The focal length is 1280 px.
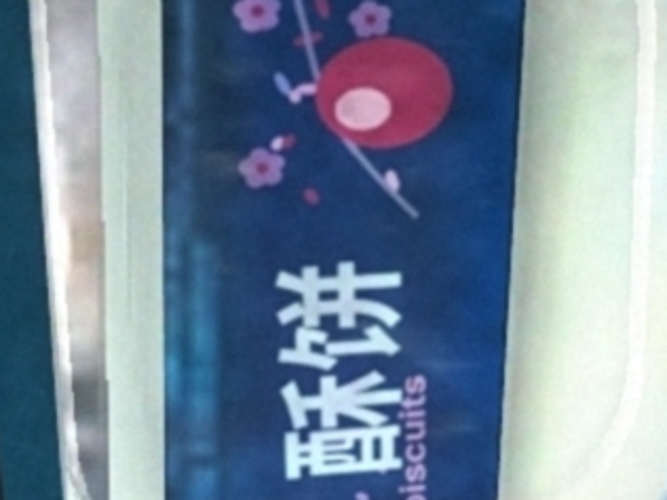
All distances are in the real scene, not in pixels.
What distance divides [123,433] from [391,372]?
6.1 cm

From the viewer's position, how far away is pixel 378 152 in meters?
0.209

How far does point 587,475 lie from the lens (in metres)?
0.256

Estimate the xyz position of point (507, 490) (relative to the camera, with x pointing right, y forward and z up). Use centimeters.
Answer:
(3.5, 25.7, -4.9)

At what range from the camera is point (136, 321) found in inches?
9.66

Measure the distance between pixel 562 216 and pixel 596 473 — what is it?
53 mm

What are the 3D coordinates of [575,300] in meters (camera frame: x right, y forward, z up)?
(0.047, 0.249, -0.010)

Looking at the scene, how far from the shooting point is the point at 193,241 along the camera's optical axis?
21.1 cm

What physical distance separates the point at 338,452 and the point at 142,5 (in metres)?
0.088

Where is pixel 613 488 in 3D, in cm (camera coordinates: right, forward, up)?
(5.6, 25.5, -4.8)

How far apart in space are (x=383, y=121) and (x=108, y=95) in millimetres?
56

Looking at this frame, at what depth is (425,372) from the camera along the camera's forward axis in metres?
0.218

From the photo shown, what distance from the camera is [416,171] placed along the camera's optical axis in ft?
0.690

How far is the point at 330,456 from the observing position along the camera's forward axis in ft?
0.725

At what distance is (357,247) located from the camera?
21.3cm

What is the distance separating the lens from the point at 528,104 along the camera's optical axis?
240 mm
